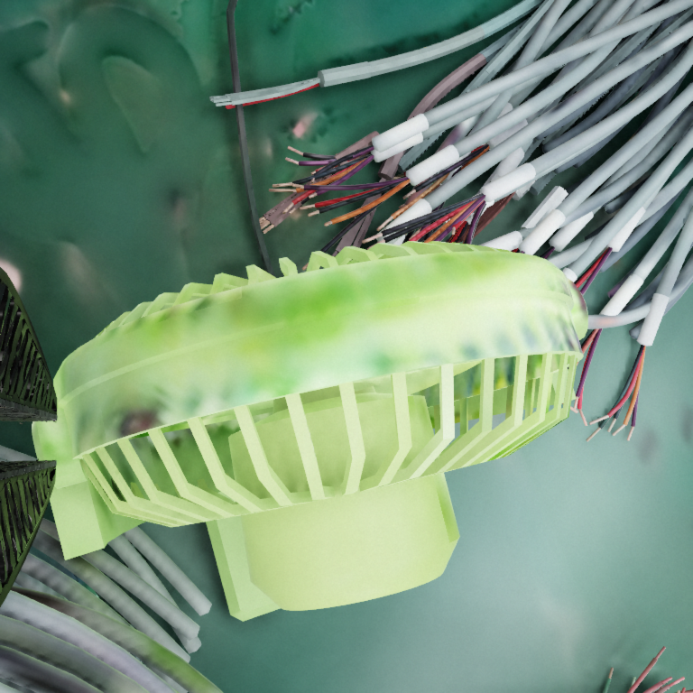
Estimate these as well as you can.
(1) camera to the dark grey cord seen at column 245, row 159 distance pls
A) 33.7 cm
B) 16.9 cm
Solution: A) 33.7 cm
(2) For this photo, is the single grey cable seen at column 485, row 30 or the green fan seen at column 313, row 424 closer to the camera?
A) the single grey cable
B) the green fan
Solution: B) the green fan
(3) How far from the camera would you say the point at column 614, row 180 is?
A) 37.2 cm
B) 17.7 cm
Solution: A) 37.2 cm
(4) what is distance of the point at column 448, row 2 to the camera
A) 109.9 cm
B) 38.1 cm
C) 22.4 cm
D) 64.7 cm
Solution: B) 38.1 cm
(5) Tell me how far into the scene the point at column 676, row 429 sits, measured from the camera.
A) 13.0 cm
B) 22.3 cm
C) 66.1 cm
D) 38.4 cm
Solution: D) 38.4 cm
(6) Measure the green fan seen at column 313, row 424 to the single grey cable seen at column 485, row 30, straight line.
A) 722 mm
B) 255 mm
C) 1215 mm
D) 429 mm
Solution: B) 255 mm
